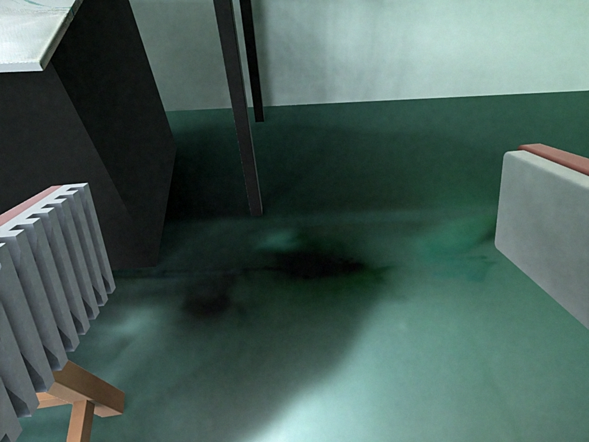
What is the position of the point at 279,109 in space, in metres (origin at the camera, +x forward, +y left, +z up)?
(1.385, 0.049, 0.355)

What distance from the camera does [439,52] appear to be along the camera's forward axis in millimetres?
1273

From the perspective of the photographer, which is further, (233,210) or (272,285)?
(233,210)

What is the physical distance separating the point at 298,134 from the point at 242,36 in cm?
31.3

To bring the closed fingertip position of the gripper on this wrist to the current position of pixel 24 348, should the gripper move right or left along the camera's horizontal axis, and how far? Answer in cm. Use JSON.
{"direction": "left", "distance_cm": 3.4}

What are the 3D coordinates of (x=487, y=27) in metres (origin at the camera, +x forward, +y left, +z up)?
(1.219, -0.542, 0.542)

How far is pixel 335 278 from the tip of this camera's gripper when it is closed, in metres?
0.918

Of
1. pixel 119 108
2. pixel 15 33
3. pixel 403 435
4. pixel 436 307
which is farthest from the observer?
pixel 436 307

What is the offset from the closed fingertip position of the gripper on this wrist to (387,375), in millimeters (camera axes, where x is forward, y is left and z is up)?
(762, -178, -299)

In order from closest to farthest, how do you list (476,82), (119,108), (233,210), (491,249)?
(119,108)
(491,249)
(233,210)
(476,82)

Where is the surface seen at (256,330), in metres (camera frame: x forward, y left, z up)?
(0.909, 0.079, -0.229)

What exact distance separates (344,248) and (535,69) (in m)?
0.865

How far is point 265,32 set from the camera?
3.973 ft

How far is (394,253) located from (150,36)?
0.888m

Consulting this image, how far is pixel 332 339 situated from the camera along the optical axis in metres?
0.890

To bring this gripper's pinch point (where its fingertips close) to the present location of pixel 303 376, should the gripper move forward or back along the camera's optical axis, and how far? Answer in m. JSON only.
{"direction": "forward", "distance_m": 0.767}

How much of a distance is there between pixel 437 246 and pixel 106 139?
0.751 meters

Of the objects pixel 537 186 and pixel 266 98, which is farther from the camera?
pixel 266 98

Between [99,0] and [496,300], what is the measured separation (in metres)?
0.989

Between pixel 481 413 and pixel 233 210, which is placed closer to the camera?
pixel 481 413

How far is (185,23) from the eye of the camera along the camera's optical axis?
1183 millimetres

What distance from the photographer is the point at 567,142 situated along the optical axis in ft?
4.062

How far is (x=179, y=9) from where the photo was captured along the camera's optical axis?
1.154m

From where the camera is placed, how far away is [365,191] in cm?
114.6

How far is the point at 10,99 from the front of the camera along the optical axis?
0.655 metres

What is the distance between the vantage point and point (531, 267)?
6.9 centimetres

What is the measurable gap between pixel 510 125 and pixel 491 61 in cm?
20.3
